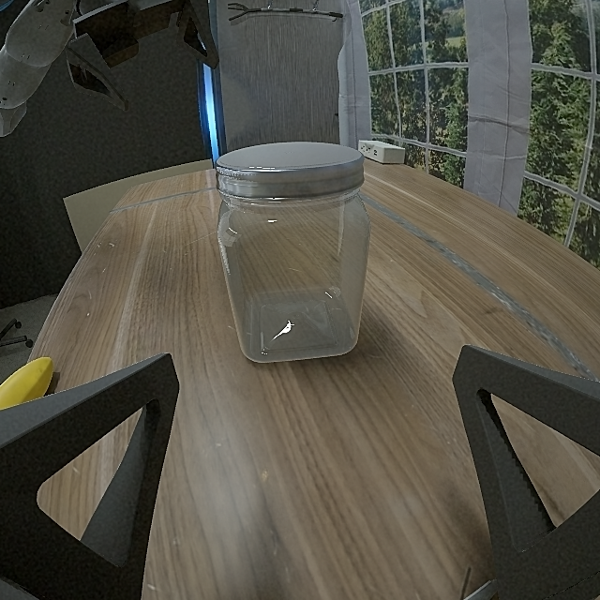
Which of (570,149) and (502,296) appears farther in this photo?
(570,149)

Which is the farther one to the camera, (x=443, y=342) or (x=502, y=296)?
(x=502, y=296)

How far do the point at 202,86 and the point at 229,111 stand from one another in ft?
0.804

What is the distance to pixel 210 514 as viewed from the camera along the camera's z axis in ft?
0.395

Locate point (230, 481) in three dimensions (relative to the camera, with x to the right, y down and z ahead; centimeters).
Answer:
(-3.7, 9.7, 13.6)

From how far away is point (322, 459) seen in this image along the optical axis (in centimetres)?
14.7

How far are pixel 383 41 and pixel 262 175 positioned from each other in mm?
818

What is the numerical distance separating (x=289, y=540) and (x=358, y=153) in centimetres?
20.6

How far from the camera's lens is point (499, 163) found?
0.442 meters

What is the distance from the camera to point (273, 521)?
11.9 centimetres

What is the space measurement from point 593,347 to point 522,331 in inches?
3.64

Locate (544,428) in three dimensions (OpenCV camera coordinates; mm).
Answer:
(164, 87, 140)

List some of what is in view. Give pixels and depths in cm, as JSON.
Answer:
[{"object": "white box", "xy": [397, 153], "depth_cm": 69.9}]

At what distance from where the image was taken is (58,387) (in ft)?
0.584

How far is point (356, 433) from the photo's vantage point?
15.9cm

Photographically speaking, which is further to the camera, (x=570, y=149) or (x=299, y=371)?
(x=570, y=149)

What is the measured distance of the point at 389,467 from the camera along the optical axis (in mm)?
140

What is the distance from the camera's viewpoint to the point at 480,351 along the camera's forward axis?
7.2cm
